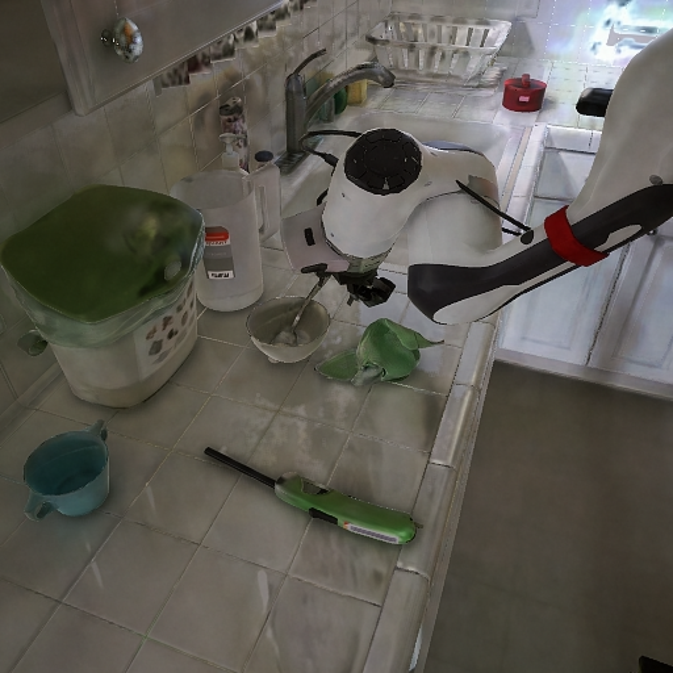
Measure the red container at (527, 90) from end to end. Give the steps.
Physical size ≈ 11.4 cm
Edges: (503, 89), (544, 96)
Size in the image = √((544 - 503)² + (96 - 89)²) = 42 px
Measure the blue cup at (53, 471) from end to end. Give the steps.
Physical size ≈ 9.9 cm
Edges: (22, 473), (108, 468)
Size in the image = √((108 - 22)² + (473 - 468)²) = 86 px
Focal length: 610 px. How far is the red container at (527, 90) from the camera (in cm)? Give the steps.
Depth = focal length · physical size / size in the image = 610 · 11.4 / 42 = 165.6 cm
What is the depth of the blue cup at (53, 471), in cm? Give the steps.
Depth = focal length · physical size / size in the image = 610 · 9.9 / 86 = 70.2 cm
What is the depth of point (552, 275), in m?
0.56
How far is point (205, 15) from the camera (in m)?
0.59
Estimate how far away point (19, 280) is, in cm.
73.6
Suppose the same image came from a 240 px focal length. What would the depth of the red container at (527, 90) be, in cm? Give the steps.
Depth = focal length · physical size / size in the image = 240 · 11.4 / 42 = 65.1 cm
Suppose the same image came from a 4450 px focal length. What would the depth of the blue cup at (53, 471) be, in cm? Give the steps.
Depth = focal length · physical size / size in the image = 4450 · 9.9 / 86 = 512.3 cm
